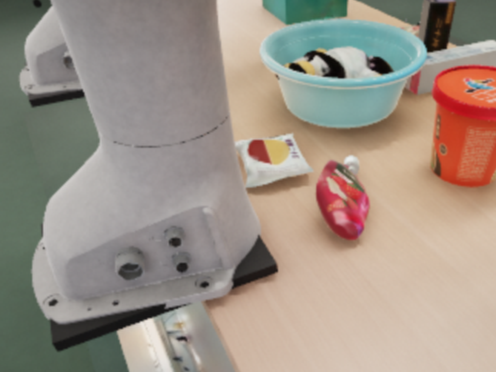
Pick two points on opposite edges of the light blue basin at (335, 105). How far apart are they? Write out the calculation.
True size ≈ 18.7 cm
Edges: (274, 73), (415, 73)
Size in the image = 415 - 274 = 141 px
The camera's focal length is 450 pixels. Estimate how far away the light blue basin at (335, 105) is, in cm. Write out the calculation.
Distance = focal length · true size / size in the image = 450 · 18.7 / 141 = 59.7 cm
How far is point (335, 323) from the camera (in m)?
0.405
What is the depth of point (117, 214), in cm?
36.8
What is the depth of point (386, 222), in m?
0.507
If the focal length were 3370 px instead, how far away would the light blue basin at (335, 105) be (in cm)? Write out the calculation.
Distance = focal length · true size / size in the image = 3370 · 18.7 / 141 = 446.9 cm
